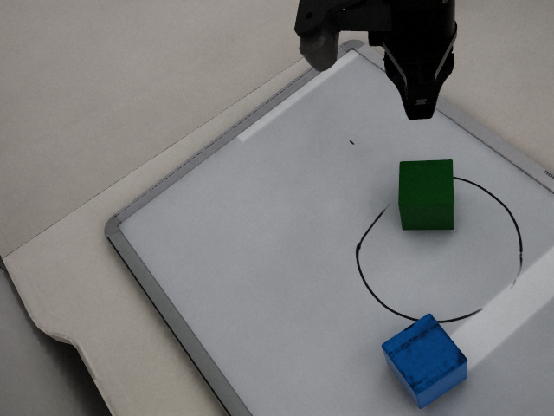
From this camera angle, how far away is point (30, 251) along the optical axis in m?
0.72

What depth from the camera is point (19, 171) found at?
2.599 feet

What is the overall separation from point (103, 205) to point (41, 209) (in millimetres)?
82

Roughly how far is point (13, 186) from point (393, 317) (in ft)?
1.65

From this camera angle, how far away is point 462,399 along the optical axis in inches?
20.05

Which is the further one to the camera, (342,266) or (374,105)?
(374,105)

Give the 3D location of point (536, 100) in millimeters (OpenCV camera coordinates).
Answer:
(272, -113, 657)

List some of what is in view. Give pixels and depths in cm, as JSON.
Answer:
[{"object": "blue cube", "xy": [415, 369], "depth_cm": 48.2}, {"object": "green cube", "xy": [427, 184], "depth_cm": 56.4}]

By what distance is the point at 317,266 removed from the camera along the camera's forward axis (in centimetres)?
60.4

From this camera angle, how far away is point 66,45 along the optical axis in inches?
35.54

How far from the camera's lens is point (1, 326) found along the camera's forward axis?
0.60m

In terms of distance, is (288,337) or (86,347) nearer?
(288,337)

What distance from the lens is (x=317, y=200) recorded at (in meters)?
0.64

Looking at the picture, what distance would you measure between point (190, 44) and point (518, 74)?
1.367 feet

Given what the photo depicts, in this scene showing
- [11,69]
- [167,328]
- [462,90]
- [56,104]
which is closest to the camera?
[167,328]

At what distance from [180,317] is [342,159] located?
234 mm

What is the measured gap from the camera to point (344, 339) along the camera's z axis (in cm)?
56.0

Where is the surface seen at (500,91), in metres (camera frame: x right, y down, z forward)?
(0.241, -0.125, 0.674)
